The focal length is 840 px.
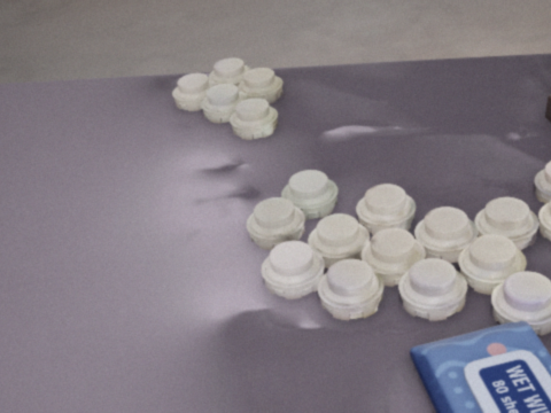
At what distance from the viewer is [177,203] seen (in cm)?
101.7

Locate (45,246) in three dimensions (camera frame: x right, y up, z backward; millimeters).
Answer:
(-267, -46, -980)

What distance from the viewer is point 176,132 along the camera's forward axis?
3.809ft

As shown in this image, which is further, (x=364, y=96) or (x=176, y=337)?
(x=364, y=96)

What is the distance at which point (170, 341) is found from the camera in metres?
0.822

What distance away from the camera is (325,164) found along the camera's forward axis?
104.7 cm

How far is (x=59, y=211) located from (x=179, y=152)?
17.9 centimetres

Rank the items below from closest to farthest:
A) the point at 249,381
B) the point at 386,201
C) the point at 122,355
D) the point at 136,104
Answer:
1. the point at 249,381
2. the point at 122,355
3. the point at 386,201
4. the point at 136,104

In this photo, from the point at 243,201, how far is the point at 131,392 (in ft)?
1.003

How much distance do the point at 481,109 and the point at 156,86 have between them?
49.0 centimetres

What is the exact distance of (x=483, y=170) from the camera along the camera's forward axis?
0.993 meters

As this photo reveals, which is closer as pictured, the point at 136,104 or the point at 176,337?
the point at 176,337

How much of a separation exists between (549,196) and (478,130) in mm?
183

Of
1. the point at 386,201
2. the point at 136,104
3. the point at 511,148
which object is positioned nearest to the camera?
the point at 386,201

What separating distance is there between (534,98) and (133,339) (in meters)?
0.627

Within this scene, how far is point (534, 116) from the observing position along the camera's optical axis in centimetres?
107.8

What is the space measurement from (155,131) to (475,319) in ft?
1.840

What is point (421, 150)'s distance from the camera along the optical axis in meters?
1.045

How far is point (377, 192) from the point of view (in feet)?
3.036

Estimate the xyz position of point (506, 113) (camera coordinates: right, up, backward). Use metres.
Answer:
(0.302, 0.122, -1.094)

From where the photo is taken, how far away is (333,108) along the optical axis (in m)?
1.161

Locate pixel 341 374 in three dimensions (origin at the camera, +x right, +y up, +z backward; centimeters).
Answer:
(6.0, -15.2, -75.8)

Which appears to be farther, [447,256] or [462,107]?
[462,107]
